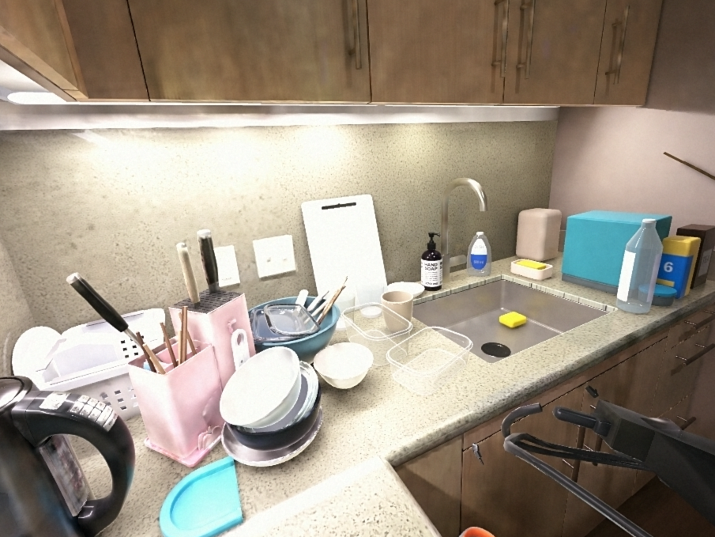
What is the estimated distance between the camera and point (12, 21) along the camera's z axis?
0.268m

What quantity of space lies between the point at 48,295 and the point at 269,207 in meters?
0.579

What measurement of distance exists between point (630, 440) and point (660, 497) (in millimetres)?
1689

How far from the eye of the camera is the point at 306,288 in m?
1.071

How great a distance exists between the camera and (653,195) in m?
1.216

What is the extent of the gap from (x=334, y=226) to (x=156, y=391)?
67.0 cm

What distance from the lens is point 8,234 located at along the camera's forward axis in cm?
69.0

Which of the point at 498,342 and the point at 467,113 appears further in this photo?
the point at 467,113

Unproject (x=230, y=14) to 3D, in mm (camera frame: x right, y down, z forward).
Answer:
(-222, -439, 535)

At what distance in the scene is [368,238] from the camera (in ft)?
3.564

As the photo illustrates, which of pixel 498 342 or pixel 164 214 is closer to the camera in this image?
pixel 164 214

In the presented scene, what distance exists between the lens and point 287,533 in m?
0.428

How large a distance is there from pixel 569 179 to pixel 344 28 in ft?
4.178

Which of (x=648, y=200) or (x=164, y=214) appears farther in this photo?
(x=648, y=200)

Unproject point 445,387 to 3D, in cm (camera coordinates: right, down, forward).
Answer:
(18.0, 24.7, 68.5)

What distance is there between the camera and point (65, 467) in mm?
381

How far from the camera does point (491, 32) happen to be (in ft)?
2.612
